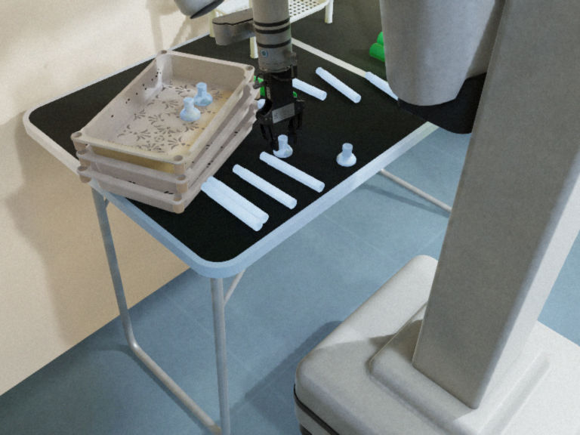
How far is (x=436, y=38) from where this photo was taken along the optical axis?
2.426ft

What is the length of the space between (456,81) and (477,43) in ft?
0.198

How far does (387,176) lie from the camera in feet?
7.268

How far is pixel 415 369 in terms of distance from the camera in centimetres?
122.2

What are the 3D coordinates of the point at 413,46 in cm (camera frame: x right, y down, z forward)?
(15.7, -21.8, 76.3)

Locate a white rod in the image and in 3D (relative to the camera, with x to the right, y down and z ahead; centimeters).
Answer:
(275, 162), at (-2.6, -9.6, 105.3)

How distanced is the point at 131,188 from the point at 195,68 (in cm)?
29.5

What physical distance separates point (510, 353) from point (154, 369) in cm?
92.7

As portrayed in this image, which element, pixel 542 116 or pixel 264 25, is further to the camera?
pixel 264 25

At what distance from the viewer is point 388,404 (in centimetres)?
120.9

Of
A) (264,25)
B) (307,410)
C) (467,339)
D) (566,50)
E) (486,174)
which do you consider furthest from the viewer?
(307,410)

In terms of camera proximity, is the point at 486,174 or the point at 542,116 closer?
the point at 542,116

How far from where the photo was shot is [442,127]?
86.7 cm

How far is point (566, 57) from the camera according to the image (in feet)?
2.251

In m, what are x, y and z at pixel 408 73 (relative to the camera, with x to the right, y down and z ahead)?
(0.160, -0.193, 0.804)

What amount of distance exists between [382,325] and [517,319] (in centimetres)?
42.1

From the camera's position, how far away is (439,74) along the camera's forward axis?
786 mm

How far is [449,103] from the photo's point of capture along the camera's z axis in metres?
0.837
